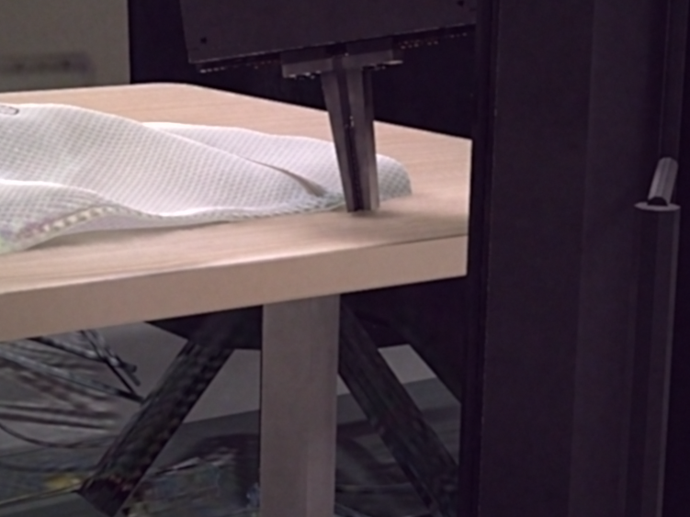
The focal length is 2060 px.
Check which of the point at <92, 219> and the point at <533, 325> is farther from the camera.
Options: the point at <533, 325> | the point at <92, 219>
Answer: the point at <92, 219>
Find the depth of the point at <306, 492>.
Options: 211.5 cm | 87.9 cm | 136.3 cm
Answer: 136.3 cm
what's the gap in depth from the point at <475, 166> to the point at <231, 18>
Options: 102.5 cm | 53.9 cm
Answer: 53.9 cm
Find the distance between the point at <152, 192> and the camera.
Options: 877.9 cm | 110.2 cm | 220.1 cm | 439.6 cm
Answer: 110.2 cm
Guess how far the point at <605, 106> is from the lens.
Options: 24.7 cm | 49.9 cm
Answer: 49.9 cm
